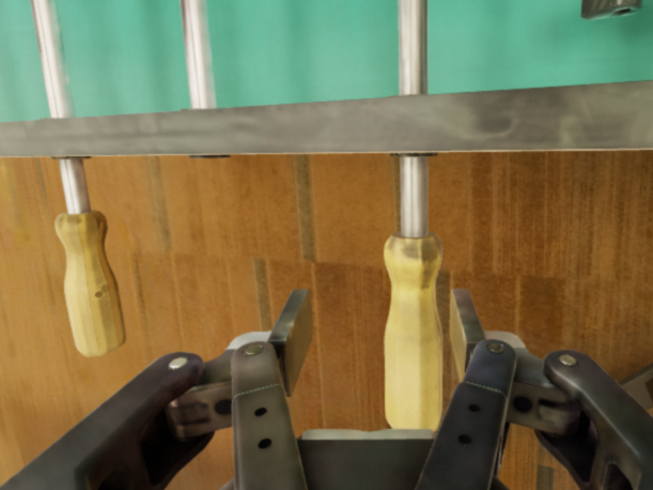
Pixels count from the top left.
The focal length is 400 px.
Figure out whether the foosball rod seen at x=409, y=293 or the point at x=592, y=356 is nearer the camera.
foosball rod seen at x=409, y=293
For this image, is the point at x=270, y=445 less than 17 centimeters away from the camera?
Yes.
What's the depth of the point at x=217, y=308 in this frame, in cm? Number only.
155.0
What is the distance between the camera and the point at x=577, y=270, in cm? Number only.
88.6
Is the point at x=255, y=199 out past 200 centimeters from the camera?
No.
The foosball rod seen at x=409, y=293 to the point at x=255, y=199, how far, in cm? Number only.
116.8
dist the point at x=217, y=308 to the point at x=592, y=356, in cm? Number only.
122.5
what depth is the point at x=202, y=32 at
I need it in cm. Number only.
27.0
